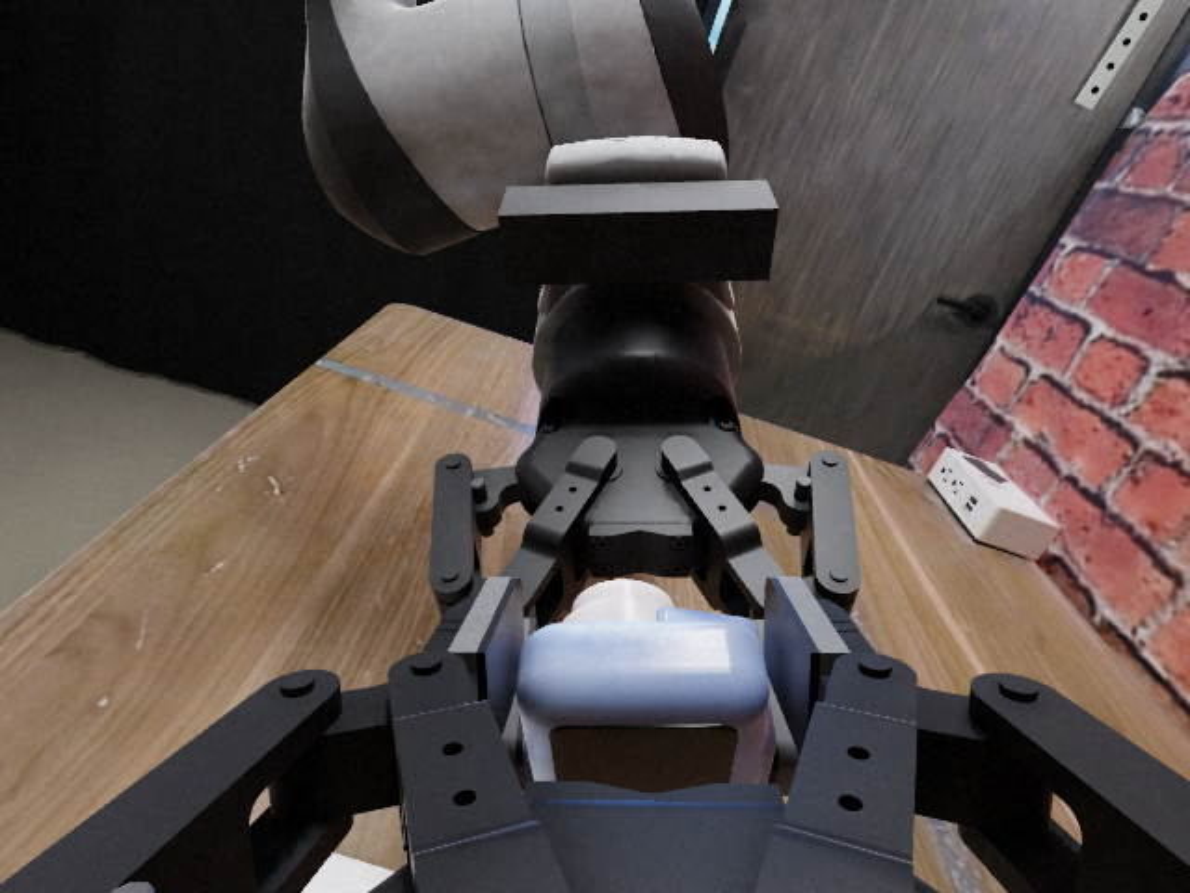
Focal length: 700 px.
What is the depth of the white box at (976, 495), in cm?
74.5
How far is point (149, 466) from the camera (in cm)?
176.0
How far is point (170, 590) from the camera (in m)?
0.346
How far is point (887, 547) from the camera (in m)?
0.647
